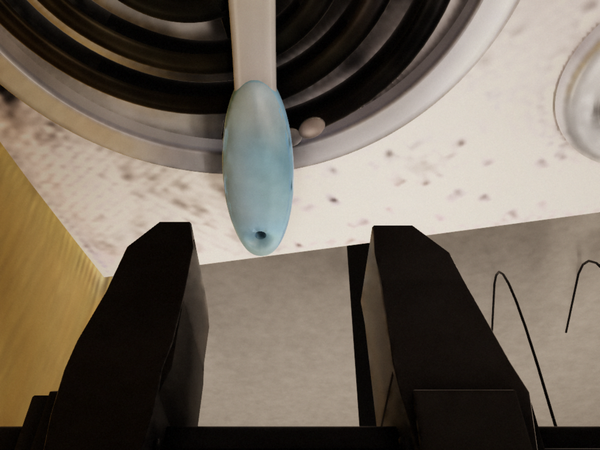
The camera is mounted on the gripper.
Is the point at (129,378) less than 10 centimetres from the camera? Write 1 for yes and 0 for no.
1
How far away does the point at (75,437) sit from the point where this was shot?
7.8 centimetres
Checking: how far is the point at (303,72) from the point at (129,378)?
7.6 centimetres
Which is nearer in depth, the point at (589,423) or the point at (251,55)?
the point at (251,55)
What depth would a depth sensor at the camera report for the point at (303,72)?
13.0 centimetres
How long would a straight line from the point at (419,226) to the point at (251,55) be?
9.3 centimetres
